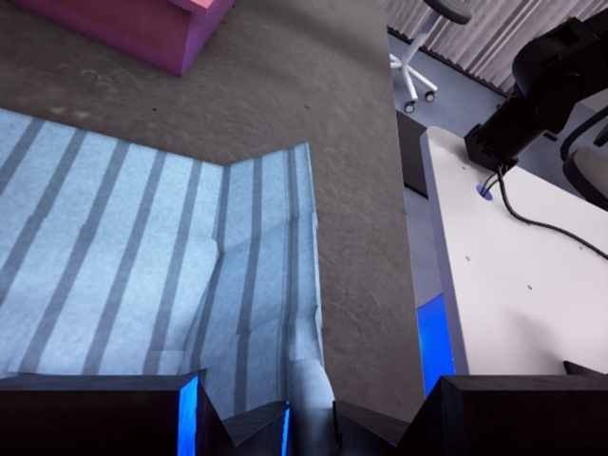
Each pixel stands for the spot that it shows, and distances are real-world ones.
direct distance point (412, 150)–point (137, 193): 186.5 cm
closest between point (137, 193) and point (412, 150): point (137, 193)
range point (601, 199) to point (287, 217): 170.5 cm
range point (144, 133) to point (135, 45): 9.7 cm
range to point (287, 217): 22.9 cm
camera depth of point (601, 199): 142.4 cm
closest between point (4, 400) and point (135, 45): point (4, 400)
